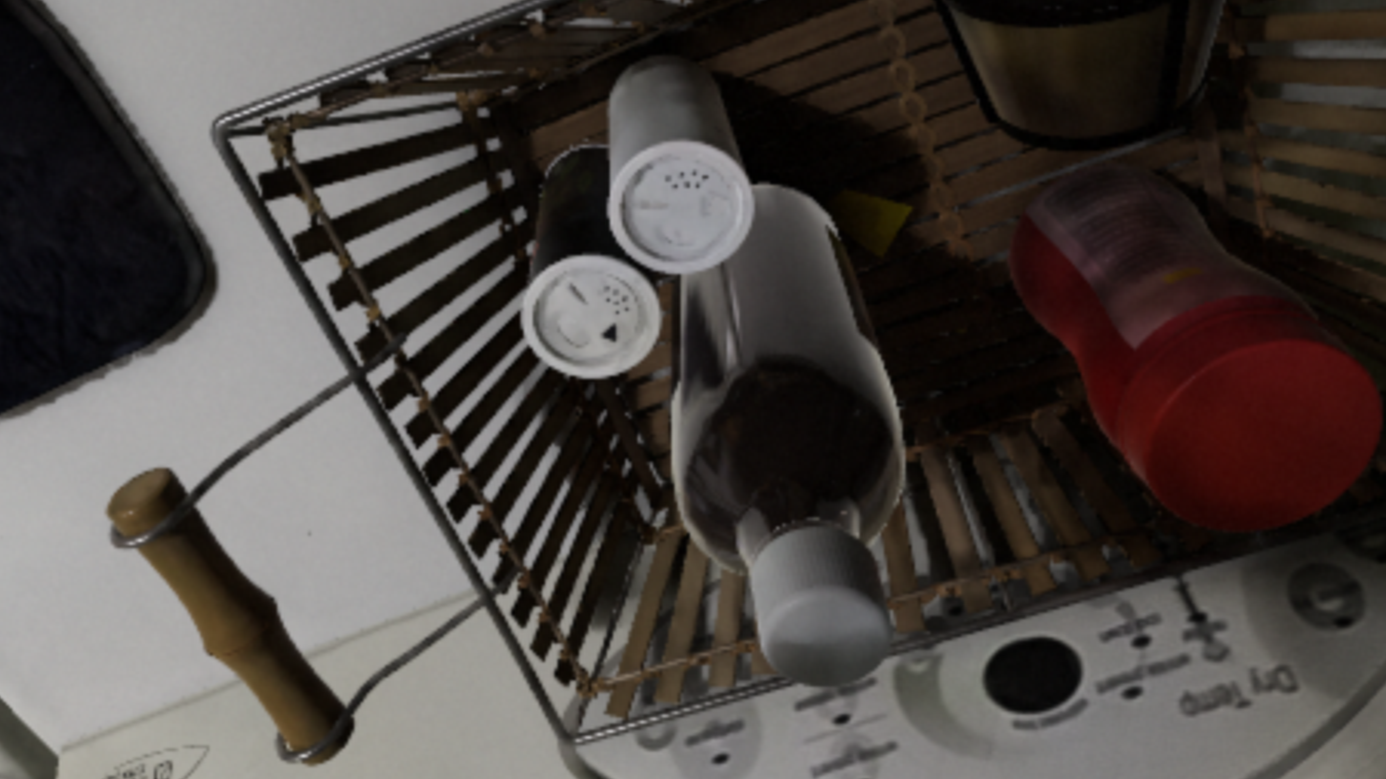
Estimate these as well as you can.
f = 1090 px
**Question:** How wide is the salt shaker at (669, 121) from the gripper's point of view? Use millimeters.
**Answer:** Probably around 38 mm.

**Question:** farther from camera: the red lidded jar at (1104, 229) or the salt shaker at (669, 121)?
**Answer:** The red lidded jar is more distant.

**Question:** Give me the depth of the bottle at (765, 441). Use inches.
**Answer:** The camera is 10.7 in from the bottle at (765, 441).

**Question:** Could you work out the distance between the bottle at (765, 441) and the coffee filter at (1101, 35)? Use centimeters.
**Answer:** It comes to 14.0 cm.

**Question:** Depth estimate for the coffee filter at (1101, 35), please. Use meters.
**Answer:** The coffee filter at (1101, 35) sits about 0.290 m away.

